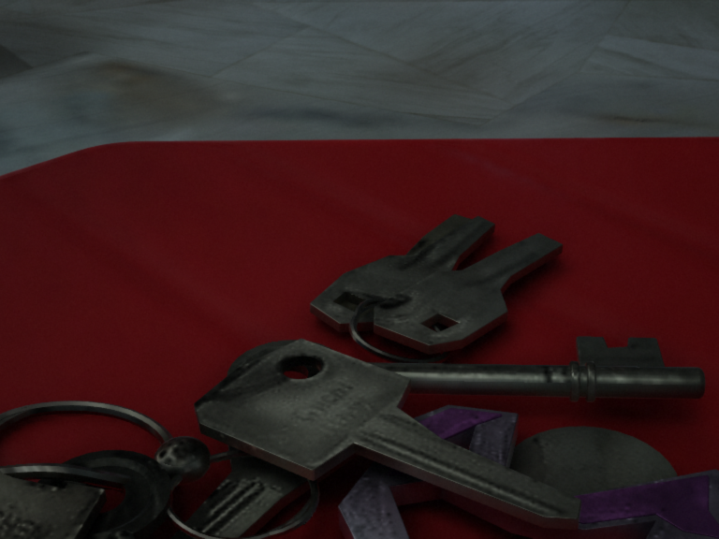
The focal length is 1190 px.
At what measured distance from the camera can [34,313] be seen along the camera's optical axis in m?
0.224

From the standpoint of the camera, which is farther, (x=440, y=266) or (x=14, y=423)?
(x=440, y=266)

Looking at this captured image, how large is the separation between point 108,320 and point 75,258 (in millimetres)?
28

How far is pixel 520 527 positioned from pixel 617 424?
3.3 cm

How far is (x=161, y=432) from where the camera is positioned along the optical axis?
0.187 m

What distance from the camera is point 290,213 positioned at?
0.259 meters

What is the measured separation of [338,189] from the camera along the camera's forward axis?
0.271 m

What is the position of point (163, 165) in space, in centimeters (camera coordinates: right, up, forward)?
(-4.7, 2.5, 28.5)

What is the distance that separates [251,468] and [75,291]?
2.87 inches

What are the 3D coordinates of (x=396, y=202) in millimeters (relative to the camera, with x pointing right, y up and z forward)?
(8, 15, 263)

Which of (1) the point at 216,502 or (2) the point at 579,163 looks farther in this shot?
(2) the point at 579,163

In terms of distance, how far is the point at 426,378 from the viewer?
0.608 ft

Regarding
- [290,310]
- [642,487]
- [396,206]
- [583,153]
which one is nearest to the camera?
[642,487]

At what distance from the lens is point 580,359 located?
189 mm

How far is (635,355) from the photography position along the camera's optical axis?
0.622 feet

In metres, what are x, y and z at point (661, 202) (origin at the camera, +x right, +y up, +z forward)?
(0.066, 0.015, 0.260)

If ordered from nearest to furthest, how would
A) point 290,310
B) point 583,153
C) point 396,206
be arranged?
point 290,310 < point 396,206 < point 583,153

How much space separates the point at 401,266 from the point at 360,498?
7.2 cm

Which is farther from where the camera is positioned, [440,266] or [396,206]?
[396,206]

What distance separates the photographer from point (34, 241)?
9.86 inches

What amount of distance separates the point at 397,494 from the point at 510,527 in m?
0.017

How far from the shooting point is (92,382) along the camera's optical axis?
0.666 ft

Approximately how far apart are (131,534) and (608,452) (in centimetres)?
7.1
